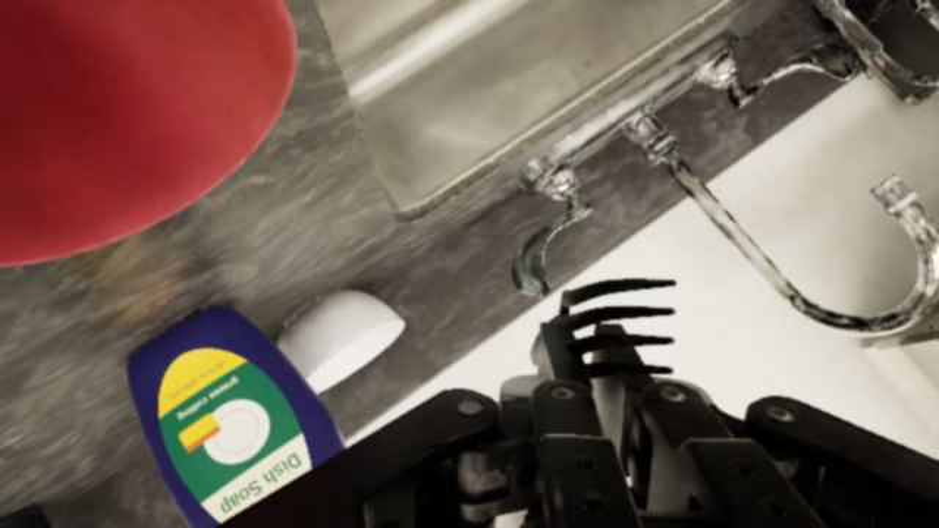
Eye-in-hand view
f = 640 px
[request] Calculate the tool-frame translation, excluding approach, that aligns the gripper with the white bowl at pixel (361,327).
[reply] left: 0.116 meters, down: 0.124 meters
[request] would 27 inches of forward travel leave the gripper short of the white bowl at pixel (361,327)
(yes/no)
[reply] no
